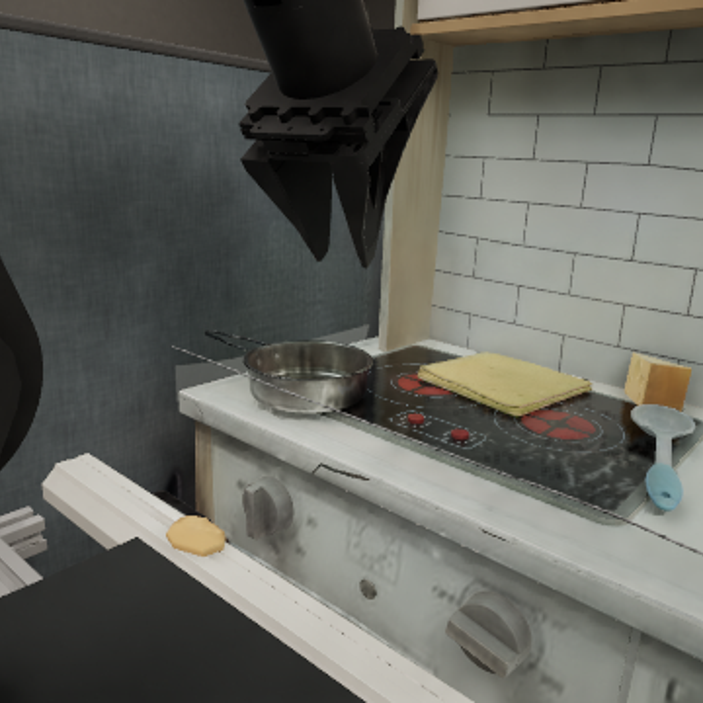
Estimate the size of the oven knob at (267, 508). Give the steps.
Real span ≈ 4.2 cm
Endpoints: (263, 474), (271, 534)
Span in the image = √((271 - 263)² + (534 - 474)²) = 61 px
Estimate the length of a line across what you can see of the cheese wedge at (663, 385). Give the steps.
Real span ≈ 4.9 cm
Endpoints: (627, 376), (687, 391)
Span in the image = √((687 - 627)² + (391 - 376)²) = 62 px
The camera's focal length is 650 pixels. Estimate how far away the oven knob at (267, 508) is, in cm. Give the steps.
Distance = focal length · real span / span in the image = 650 · 4.2 / 61 = 44.8 cm
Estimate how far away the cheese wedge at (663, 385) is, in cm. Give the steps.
Distance = focal length · real span / span in the image = 650 · 4.9 / 62 = 51.4 cm
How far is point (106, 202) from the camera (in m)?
0.51
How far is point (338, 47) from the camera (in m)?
0.32
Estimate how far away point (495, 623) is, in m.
0.34
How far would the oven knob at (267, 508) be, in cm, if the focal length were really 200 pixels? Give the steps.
Distance = focal length · real span / span in the image = 200 · 4.2 / 61 = 13.8 cm
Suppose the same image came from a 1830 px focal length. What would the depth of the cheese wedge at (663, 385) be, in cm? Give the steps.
Distance = focal length · real span / span in the image = 1830 · 4.9 / 62 = 144.6 cm
